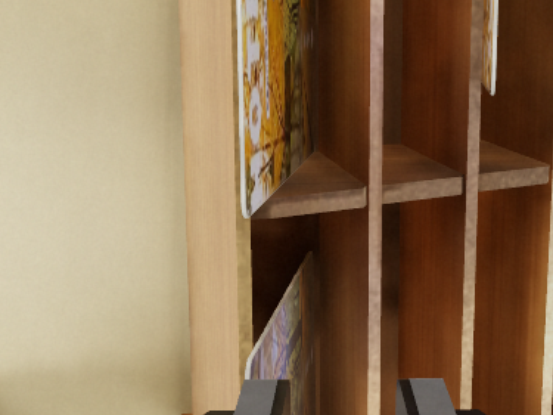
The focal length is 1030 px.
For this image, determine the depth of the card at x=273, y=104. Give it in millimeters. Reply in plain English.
The distance between the lens and the card at x=273, y=104 is 198 mm.

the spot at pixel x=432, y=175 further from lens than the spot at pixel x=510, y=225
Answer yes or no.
no

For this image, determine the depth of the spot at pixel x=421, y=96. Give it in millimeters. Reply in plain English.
From the lens, the spot at pixel x=421, y=96 is about 251 mm away.

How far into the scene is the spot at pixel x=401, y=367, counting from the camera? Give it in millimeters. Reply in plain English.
From the look of it, the spot at pixel x=401, y=367 is 278 mm from the camera.

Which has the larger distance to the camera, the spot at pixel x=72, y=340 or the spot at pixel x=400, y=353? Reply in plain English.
From the camera's viewpoint, the farther of the spot at pixel x=72, y=340 and the spot at pixel x=400, y=353 is the spot at pixel x=72, y=340.

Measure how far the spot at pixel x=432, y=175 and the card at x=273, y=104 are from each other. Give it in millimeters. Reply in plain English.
The vector from the spot at pixel x=432, y=175 to the card at x=273, y=104 has a length of 44 mm.

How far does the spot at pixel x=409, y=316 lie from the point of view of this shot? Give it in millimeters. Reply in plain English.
From the lens, the spot at pixel x=409, y=316 is about 269 mm away.

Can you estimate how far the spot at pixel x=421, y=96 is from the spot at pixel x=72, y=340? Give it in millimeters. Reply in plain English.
The distance from the spot at pixel x=72, y=340 to the spot at pixel x=421, y=96 is 150 mm.

